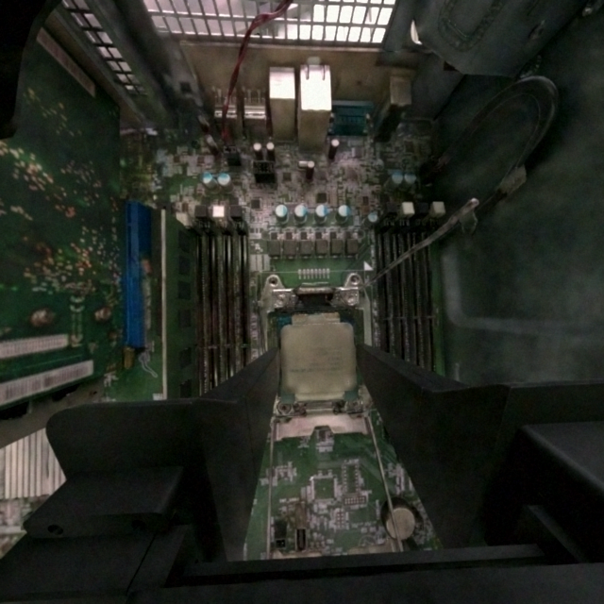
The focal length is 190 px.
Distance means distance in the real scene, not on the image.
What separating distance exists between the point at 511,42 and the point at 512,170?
1.91 inches

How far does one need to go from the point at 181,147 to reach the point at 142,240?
0.225 ft

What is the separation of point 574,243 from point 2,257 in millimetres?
214

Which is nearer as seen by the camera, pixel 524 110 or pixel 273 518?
pixel 524 110

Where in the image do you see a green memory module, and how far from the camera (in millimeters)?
(174, 263), 98 millimeters

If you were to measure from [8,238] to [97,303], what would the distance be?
37 mm

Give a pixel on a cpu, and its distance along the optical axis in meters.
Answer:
(333, 375), 0.106 meters

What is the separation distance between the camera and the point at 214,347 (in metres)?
0.12

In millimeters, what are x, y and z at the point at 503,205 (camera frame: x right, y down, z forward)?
(106, -51, 98)

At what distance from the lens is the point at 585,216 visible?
0.233 ft

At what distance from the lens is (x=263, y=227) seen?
0.420ft

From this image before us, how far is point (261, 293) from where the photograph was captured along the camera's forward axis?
0.13 meters

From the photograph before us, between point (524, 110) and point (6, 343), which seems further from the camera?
point (524, 110)

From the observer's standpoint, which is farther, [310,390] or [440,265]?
[440,265]

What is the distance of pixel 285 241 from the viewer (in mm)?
121

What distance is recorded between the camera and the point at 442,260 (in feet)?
0.44

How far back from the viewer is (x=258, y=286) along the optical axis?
12.3cm

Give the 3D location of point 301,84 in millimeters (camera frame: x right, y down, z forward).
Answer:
(0, -119, 102)

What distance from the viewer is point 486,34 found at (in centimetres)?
7.6
